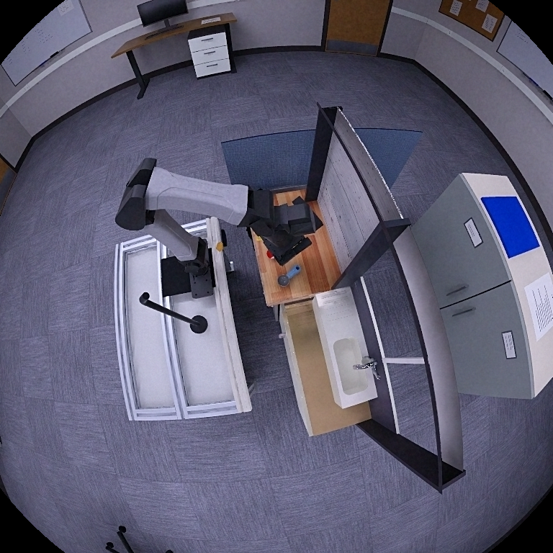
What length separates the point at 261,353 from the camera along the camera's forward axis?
118.2cm

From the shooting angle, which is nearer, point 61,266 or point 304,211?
point 304,211

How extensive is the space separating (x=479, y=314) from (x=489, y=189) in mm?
517

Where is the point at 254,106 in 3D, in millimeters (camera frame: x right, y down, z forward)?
(-203, -1567, 1828)

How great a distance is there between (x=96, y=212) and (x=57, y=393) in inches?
56.12

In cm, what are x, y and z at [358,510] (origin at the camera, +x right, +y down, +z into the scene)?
(48.0, 136.0, 86.1)

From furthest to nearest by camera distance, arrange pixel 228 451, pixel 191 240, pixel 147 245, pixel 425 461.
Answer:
pixel 228 451 > pixel 147 245 > pixel 191 240 > pixel 425 461

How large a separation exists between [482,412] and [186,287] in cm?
190.8

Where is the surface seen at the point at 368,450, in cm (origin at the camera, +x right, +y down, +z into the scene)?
(49.9, 94.5, 99.8)

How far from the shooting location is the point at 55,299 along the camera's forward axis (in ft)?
4.16

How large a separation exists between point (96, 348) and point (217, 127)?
1.93 m

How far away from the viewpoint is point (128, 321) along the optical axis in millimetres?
743

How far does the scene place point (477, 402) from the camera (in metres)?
1.03

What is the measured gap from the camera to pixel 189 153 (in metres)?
1.64

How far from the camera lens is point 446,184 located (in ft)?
5.09

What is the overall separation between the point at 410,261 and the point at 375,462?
1.25 meters

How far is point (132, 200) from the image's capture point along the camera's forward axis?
0.33 metres

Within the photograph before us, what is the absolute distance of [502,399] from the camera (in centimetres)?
100.9

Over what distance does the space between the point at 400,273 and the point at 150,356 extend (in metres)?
0.78

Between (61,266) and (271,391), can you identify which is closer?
(271,391)

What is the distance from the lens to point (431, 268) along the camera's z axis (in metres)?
1.01

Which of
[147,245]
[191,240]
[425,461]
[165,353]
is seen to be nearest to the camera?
[425,461]

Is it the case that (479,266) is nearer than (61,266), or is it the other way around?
(479,266)
